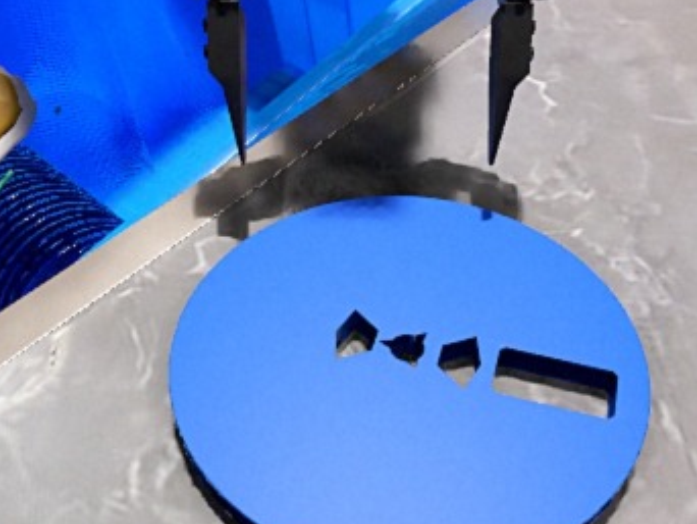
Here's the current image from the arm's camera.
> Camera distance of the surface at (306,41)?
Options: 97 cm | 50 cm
97 cm
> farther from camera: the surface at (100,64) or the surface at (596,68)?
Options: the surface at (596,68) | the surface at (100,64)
the surface at (100,64)
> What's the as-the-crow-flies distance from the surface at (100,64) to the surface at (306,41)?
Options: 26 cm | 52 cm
26 cm
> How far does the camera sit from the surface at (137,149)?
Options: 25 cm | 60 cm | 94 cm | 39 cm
94 cm
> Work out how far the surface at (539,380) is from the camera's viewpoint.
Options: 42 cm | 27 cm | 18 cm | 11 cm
27 cm
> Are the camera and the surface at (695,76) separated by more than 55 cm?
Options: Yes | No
No
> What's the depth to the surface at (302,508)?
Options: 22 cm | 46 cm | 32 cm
22 cm
